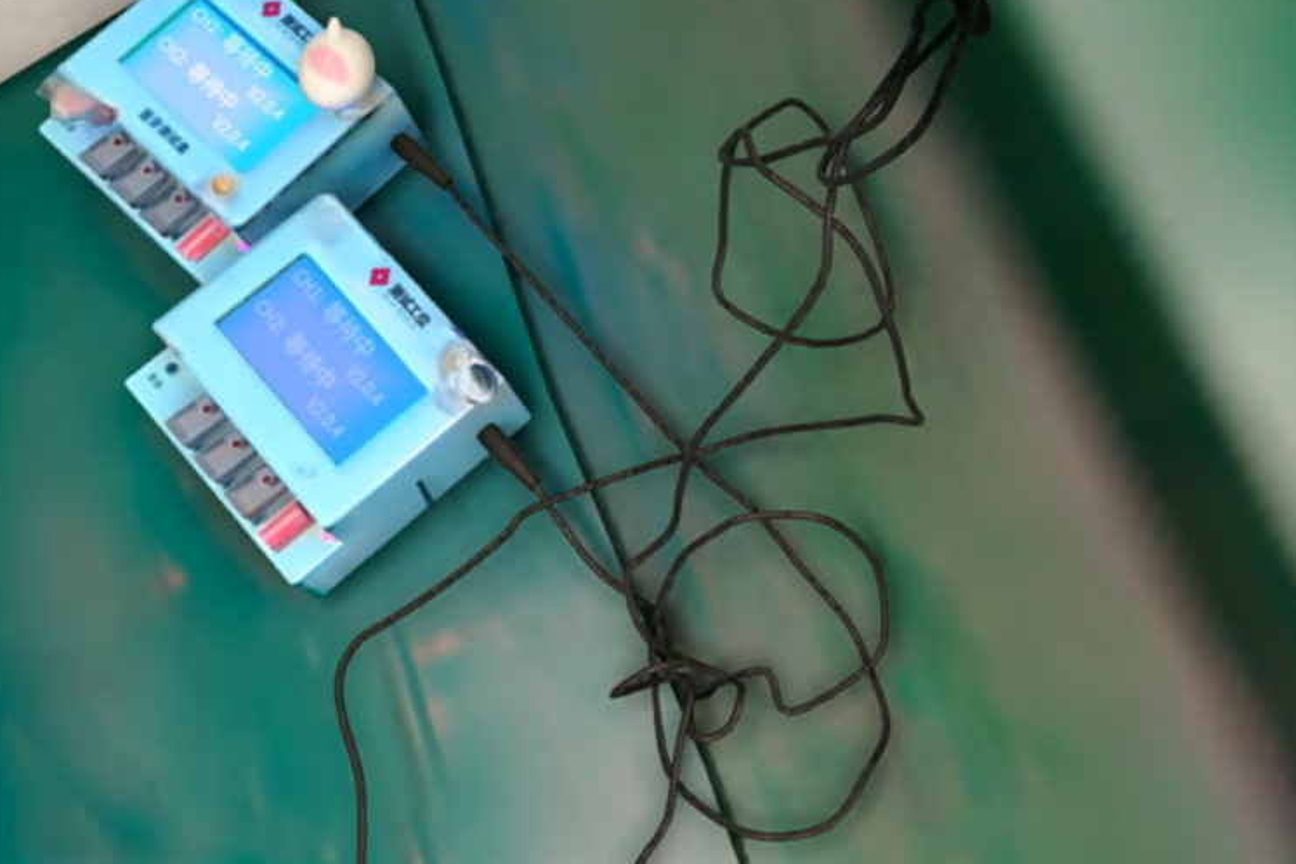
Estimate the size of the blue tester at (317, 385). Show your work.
Actual size ≈ 10.9 cm
Endpoints: (221, 270), (422, 511)
Apparent size = √((422 − 221)² + (511 − 270)²) = 314 px
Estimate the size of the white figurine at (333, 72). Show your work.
Actual size ≈ 2.9 cm
Endpoints: (309, 100), (363, 38)
Apparent size = √((363 − 309)² + (100 − 38)²) = 82 px
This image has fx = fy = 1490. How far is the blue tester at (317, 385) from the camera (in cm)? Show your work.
Depth = focal length × actual size ÷ apparent size = 1490 × 10.9 ÷ 314 = 51.7 cm
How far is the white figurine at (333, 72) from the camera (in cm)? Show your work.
Depth = focal length × actual size ÷ apparent size = 1490 × 2.9 ÷ 82 = 52.7 cm
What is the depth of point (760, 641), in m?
0.539
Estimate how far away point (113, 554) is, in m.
0.535
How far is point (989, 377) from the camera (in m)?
0.572
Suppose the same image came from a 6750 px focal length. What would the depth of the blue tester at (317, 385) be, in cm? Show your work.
Depth = focal length × actual size ÷ apparent size = 6750 × 10.9 ÷ 314 = 234.3 cm
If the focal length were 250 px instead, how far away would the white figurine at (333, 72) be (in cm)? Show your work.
Depth = focal length × actual size ÷ apparent size = 250 × 2.9 ÷ 82 = 8.8 cm
